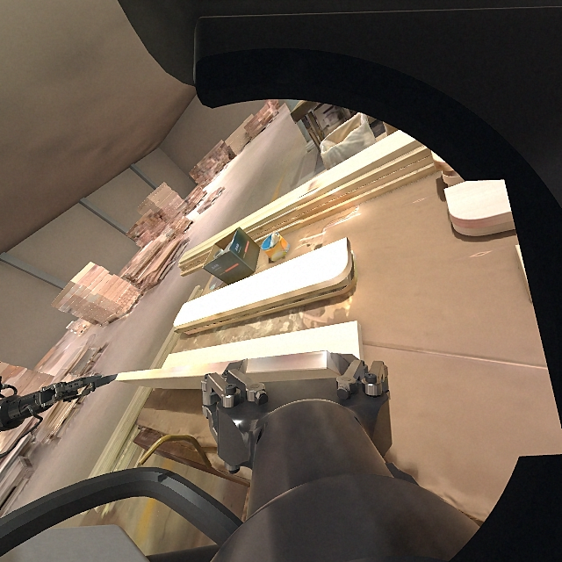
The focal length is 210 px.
As far as I can tell, the dark cardboard box near x=247, y=248 is 69.5 cm from the camera.
The point at x=154, y=436 has a depth from the camera of 53.0 cm.
In the real scene, the long board near x=427, y=171 and the dark cardboard box near x=247, y=248 are separated by 51.3 cm, point to point.
